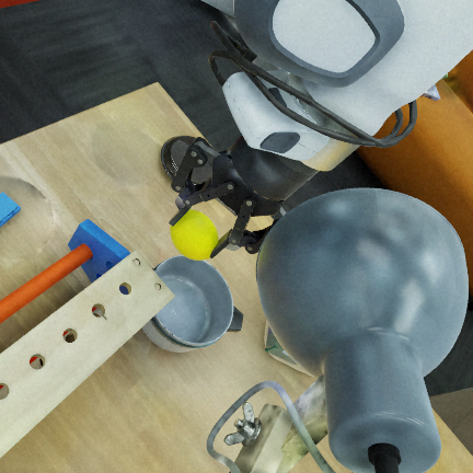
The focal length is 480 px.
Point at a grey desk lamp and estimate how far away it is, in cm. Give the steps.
Pixel: (367, 325)
Edge pixels: (319, 468), (370, 188)
Size in pixels = sqrt((370 - 319)^2 + (468 - 188)^2) = 285 px
Physical size ≈ 18.3 cm
Distance = focal length * physical size / size in pixels = 480 * 18.3 / 285 = 30.8 cm
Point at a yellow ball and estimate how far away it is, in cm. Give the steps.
Pixel: (200, 235)
Edge pixels: (180, 219), (210, 253)
Size in pixels = sqrt((210 - 180)^2 + (253 - 219)^2) = 45 px
Physical size ≈ 5.3 cm
Distance = focal length * physical size / size in pixels = 480 * 5.3 / 45 = 56.5 cm
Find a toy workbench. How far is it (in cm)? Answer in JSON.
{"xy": [2, 418], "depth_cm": 41.5}
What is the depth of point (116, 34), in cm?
202.1
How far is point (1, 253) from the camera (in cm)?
60.4
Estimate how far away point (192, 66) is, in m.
2.15
